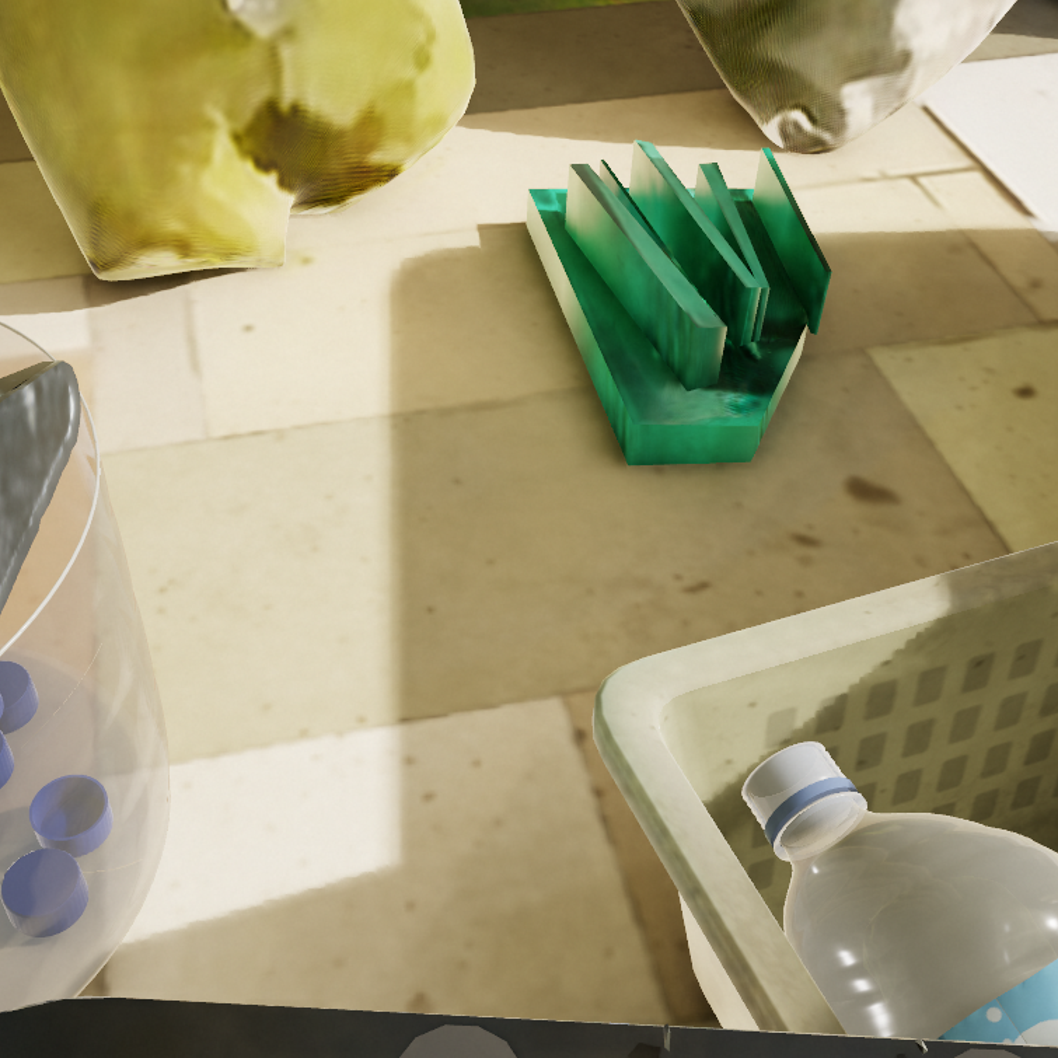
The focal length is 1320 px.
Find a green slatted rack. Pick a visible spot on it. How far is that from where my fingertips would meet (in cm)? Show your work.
Where the fingertips would meet: pixel (609, 354), depth ~ 13.3 cm
Green slatted rack: pixel (687, 314), depth ~ 67.3 cm
Forward = object depth - fingertip depth = 67.3 - 13.3 = 54.0 cm
Right of the fingertips ~ 9.6 cm
Down from the fingertips ~ -8.8 cm
Total distance = sqrt(forward**2 + right**2 + down**2) = sqrt(54.0**2 + 9.6**2 + (-8.8)**2) = 55.5 cm
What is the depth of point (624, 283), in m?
0.739
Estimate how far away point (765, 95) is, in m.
0.929
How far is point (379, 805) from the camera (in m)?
0.546
